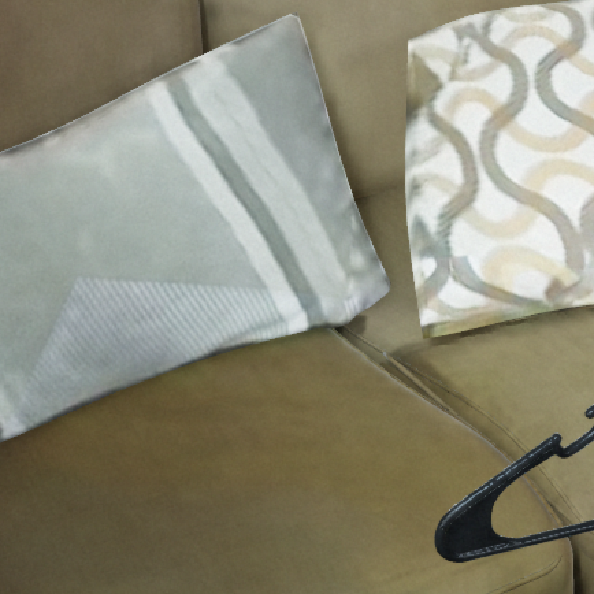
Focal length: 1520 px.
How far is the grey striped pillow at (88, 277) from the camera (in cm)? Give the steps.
Actual span ~ 28.8 cm
Edge pixels: (32, 139), (132, 385)
Apparent span = sqrt((132 - 32)**2 + (385 - 139)**2) = 266 px
Depth = focal length * actual span / apparent span = 1520 * 28.8 / 266 = 164.6 cm
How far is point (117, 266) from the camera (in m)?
1.62
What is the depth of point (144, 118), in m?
1.70
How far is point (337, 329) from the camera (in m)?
1.70
